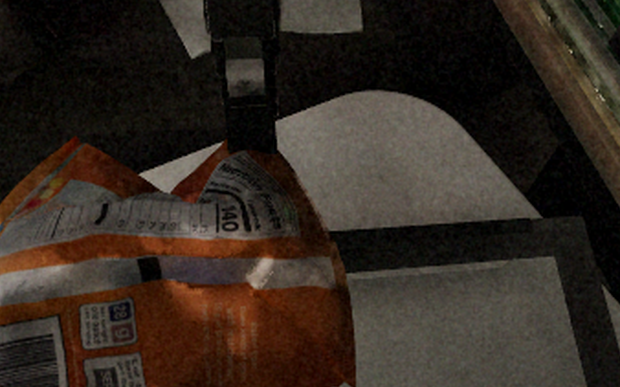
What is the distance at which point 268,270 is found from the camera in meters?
0.20

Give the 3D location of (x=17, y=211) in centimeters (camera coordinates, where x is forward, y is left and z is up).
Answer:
(23.0, 11.5, -0.8)

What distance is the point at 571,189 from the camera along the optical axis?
54.3 cm

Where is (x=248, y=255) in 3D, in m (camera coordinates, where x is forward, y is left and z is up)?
(0.201, 0.021, -0.023)

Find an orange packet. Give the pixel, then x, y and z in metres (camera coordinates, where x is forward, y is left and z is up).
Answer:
[61, 274], at (0.193, 0.083, -0.028)

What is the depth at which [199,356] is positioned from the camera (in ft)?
0.67

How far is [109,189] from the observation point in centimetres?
23.2

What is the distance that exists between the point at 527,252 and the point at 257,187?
19.6 centimetres

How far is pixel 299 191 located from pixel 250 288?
0.05m

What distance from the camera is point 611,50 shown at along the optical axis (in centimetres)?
47.3

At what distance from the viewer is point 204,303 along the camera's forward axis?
0.679 feet

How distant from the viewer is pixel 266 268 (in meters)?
0.20

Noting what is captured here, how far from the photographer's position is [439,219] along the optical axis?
40.3 cm
